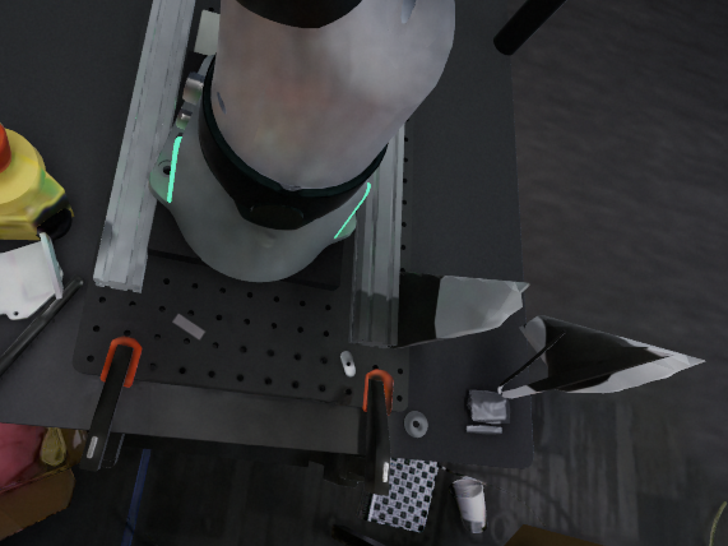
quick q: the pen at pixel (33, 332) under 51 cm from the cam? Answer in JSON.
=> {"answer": true}
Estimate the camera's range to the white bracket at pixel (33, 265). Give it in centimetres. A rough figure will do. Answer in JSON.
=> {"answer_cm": 34}
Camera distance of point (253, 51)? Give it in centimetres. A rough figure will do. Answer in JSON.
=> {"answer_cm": 19}
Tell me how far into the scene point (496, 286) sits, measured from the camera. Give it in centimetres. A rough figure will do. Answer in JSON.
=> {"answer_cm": 33}
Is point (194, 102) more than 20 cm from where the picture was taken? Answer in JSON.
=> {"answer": true}
